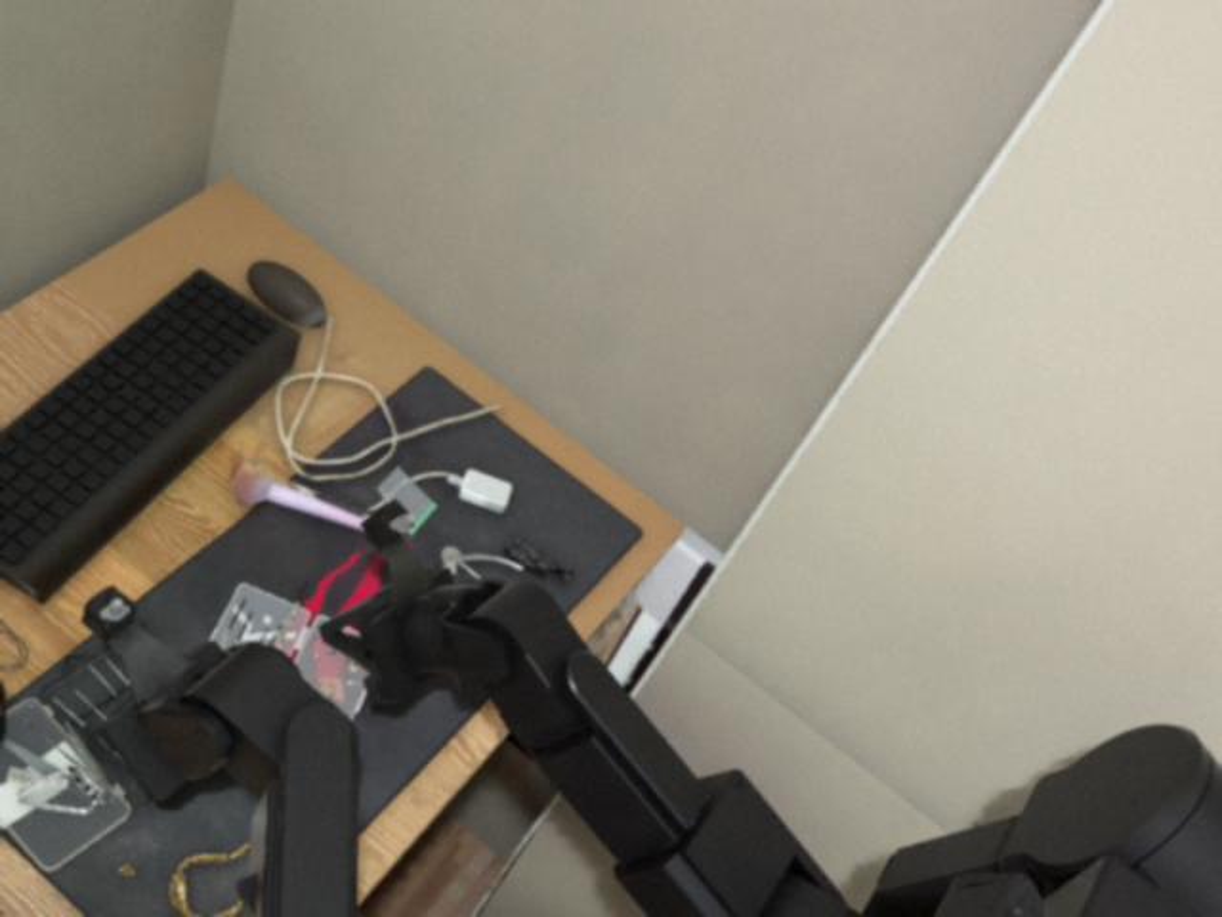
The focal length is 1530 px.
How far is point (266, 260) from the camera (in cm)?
150.4
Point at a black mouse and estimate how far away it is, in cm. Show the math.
Position in the image: (264, 279)
Endpoints: (248, 267), (326, 319)
Span in pixels = √((326 - 248)² + (319 - 267)²) = 94 px
Real span ≈ 9.2 cm
Depth = focal length · real span / span in pixels = 1530 · 9.2 / 94 = 149.7 cm
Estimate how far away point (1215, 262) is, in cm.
81.2
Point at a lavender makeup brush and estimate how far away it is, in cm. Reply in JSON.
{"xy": [268, 486], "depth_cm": 133.7}
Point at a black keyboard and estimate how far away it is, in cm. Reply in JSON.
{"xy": [151, 411], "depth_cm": 135.9}
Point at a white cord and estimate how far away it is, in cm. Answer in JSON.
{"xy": [350, 476], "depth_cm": 139.8}
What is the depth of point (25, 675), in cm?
119.5
